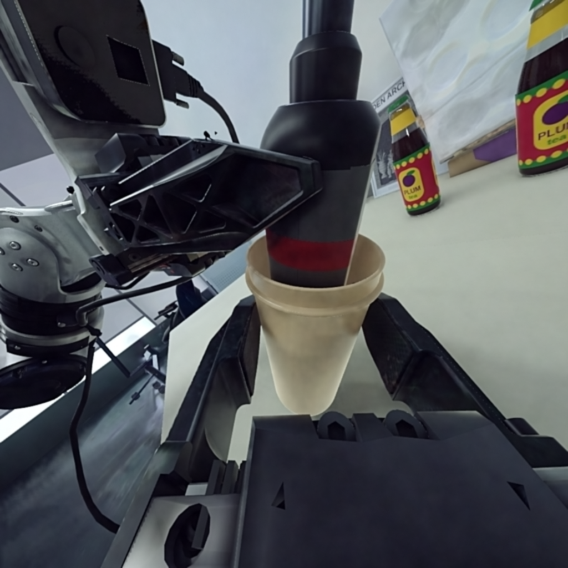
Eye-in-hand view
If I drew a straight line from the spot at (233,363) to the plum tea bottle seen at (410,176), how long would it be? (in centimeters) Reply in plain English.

The 3D distance between the spot at (233,363) and the plum tea bottle seen at (410,176) comes to 38.9 cm.

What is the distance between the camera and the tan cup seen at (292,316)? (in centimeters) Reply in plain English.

The range from the camera to the tan cup seen at (292,316) is 6.3 cm.

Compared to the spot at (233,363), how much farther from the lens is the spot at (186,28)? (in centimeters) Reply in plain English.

In this image, the spot at (186,28) is behind the spot at (233,363) by roughly 70.4 cm.

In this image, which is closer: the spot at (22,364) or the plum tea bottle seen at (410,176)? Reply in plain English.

Of the plum tea bottle seen at (410,176) and the spot at (22,364), the one nearer the lens is the spot at (22,364).

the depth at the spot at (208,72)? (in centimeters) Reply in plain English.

The range from the camera to the spot at (208,72) is 82.5 cm.

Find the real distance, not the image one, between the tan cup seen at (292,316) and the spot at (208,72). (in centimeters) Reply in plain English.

The Euclidean distance from the tan cup seen at (292,316) to the spot at (208,72) measures 128.9 cm.

